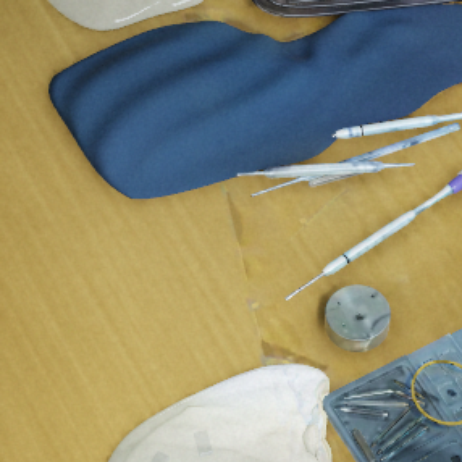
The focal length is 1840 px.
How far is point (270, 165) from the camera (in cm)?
87.2
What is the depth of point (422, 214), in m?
0.864
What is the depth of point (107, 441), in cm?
78.8
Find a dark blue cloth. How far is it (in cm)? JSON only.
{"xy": [241, 115], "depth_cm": 87.5}
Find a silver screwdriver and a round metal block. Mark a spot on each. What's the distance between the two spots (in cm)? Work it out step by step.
Silver screwdriver: pixel (333, 267), depth ≈ 83.8 cm
Round metal block: pixel (354, 331), depth ≈ 81.3 cm
Offset across the image ≈ 3.0 cm
Depth offset = 83.8 − 81.3 = 2.5 cm
Distance = √(offset across the image² + depth offset²) = √(3.0² + 2.5²) = 3.9 cm
